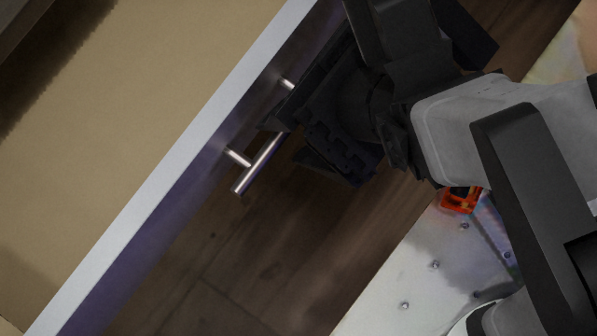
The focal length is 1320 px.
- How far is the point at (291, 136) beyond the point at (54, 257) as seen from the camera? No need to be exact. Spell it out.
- eighty-two centimetres
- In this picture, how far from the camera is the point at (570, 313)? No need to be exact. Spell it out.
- sixty centimetres
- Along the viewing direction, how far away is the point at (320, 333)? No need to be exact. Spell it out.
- one hundred eighty-five centimetres
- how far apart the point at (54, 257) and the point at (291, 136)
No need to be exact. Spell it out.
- eighty-five centimetres
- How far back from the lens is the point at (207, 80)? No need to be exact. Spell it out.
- one hundred fourteen centimetres
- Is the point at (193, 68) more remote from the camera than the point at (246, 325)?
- no
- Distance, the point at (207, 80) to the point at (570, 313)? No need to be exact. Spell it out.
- sixty centimetres
